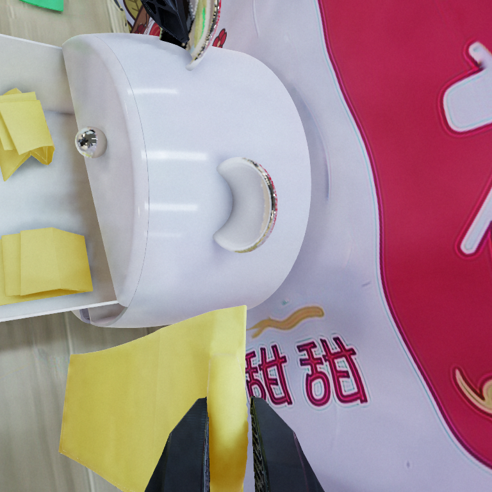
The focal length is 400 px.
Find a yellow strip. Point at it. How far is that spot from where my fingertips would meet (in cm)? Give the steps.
Where the fingertips would meet: pixel (224, 403), depth ≈ 10.7 cm
Yellow strip: pixel (38, 276), depth ≈ 31.0 cm
Ahead = object depth − fingertip depth = 31.0 − 10.7 = 20.3 cm
Right of the fingertips ≈ -14.0 cm
Down from the fingertips ≈ -1.8 cm
Total distance = √(ahead² + right² + down²) = √(20.3² + (-14.0)² + (-1.8)²) = 24.7 cm
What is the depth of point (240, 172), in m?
0.260
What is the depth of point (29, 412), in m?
0.381
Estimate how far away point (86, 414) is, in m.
0.198
